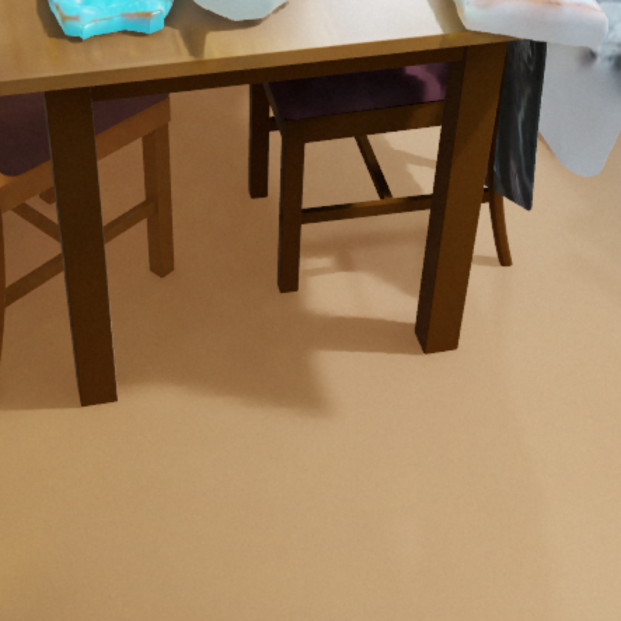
Between point <365, 63> and point <460, 191>, what's the distance?
1: 0.14 m
2: 0.34 m
3: 0.22 m
2
Could you check if point <90, 177> is closer to the camera than 1 m?
1: Yes
2: No
2
Give me the direct distance from point <90, 177> to point <516, 166>.
1: 0.44 m
2: 0.84 m
2
